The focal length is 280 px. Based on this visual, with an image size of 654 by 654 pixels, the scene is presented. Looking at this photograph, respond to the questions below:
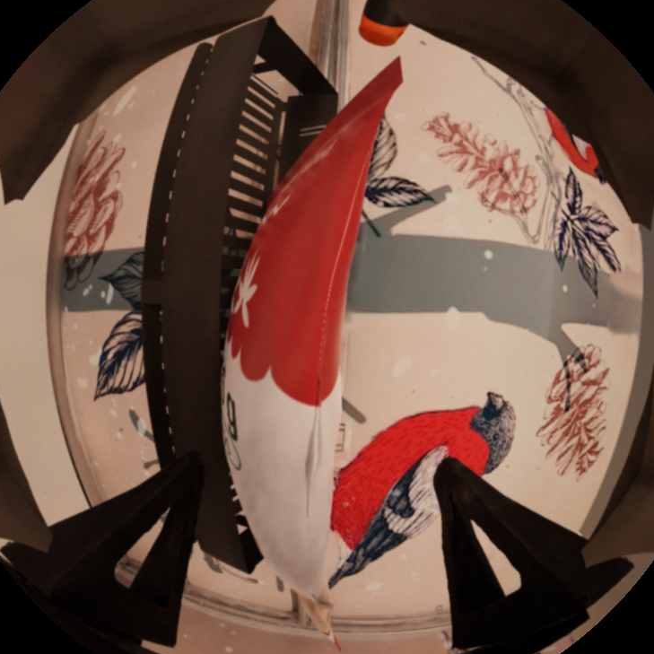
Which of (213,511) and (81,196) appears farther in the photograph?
(81,196)

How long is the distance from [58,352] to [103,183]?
27.2 cm

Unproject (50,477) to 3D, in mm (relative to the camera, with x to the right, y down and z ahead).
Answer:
(-425, 232, 225)

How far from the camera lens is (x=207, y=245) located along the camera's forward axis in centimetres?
11.2

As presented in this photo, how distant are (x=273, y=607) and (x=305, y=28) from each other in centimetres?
99.1

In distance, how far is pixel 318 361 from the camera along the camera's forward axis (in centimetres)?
6.0

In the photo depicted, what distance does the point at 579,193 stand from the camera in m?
0.239

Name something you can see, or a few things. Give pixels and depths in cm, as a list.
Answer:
- black basket (185, 294): 11.8 cm

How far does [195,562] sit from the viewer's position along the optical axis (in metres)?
0.338

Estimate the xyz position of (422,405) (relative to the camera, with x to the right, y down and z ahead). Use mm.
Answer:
(108, 87, 290)

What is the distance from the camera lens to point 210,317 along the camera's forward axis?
0.373ft

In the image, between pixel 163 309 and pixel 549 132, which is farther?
pixel 549 132

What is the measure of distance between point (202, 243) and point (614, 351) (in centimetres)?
51.9

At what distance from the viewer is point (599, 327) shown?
0.260 metres

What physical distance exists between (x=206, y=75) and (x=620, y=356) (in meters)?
0.586

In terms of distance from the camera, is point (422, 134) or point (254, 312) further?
point (422, 134)

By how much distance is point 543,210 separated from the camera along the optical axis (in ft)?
0.829

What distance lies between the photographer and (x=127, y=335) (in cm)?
30.9
